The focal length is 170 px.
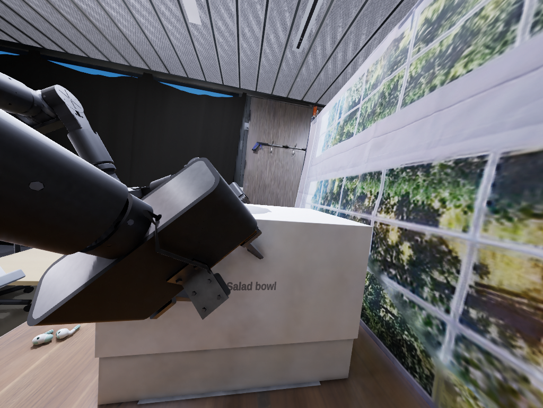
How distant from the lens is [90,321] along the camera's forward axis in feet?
0.41

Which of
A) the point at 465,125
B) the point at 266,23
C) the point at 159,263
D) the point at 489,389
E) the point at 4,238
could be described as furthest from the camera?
the point at 266,23

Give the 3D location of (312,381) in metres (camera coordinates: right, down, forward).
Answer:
(0.069, 0.303, 0.294)

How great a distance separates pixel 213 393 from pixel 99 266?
11.45 inches

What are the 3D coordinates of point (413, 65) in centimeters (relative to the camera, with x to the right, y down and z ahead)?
(34.4, -33.5, 41.7)

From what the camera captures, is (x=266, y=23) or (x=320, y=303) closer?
(x=320, y=303)

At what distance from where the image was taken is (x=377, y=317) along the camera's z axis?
398 mm

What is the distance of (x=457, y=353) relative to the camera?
0.25m

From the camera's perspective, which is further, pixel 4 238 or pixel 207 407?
pixel 207 407

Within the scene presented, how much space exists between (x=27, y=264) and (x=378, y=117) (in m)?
1.90

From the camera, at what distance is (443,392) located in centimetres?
26.3

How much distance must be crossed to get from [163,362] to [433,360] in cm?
41.9

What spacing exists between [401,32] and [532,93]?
1.364ft

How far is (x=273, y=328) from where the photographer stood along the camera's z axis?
0.880ft

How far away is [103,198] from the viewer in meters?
0.09

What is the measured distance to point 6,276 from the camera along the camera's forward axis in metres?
0.49

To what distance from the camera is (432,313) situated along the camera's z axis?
0.958ft
